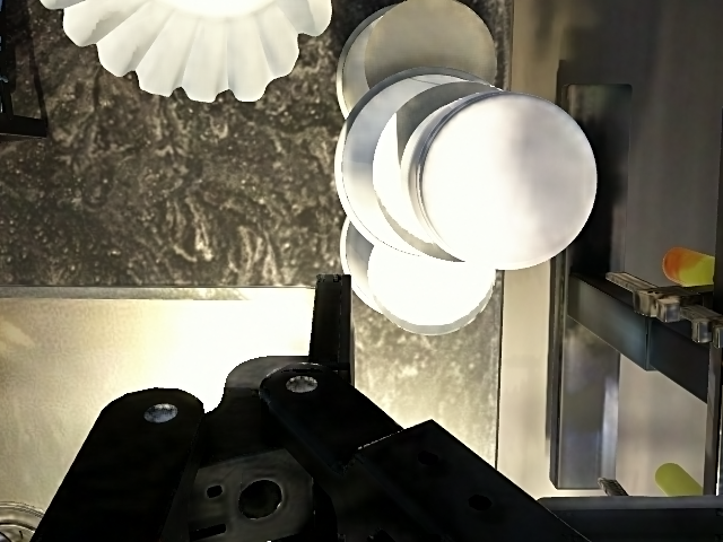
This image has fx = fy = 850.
distance from camera to the spot at pixel 314,525 - 11.9 centimeters
the spot at pixel 275,289 observed depth - 64.9 centimeters
which farther the spot at pixel 155,80 vs the spot at pixel 522,117 - The spot at pixel 155,80
dist the spot at pixel 155,80 to the spot at pixel 481,53 - 16.8 centimeters
3D distance between the spot at pixel 10,223 and the spot at pixel 275,289 - 21.0 centimeters
depth of the spot at pixel 481,53 - 38.6 centimeters
the spot at pixel 203,25 depth (from camera) - 47.1 centimeters
